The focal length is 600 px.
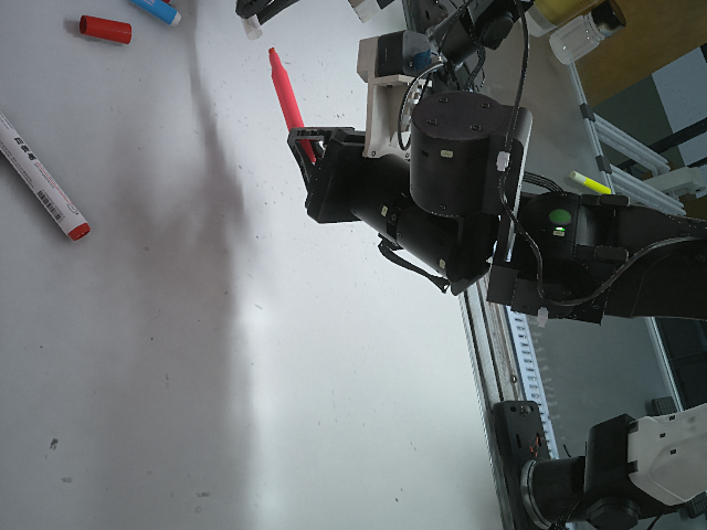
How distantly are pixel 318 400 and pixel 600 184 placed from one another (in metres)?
0.782

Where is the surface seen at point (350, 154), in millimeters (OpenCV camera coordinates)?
(-2, -81, 436)

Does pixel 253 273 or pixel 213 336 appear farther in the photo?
pixel 253 273

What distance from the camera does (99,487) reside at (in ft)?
1.259

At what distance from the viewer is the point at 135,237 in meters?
0.462

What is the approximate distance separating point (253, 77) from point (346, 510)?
0.426 meters

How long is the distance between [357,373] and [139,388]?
0.691ft

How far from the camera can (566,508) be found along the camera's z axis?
1.887ft

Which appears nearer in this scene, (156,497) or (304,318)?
(156,497)

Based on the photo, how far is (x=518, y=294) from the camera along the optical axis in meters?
0.382

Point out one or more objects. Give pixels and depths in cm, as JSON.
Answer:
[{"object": "red pen cap", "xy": [112, 27], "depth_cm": 49.7}, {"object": "blue pen", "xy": [158, 9], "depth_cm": 54.3}, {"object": "clear jar", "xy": [588, 31], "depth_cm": 116.3}]

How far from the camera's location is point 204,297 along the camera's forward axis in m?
0.484

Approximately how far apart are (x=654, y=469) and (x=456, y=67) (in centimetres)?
58.8

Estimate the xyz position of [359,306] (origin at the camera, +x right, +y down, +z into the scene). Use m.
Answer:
(0.006, 0.042, 0.598)

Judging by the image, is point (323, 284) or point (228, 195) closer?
point (228, 195)

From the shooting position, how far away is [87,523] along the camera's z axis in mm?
372

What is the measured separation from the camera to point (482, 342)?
2.345 ft

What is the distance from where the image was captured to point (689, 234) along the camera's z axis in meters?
0.368
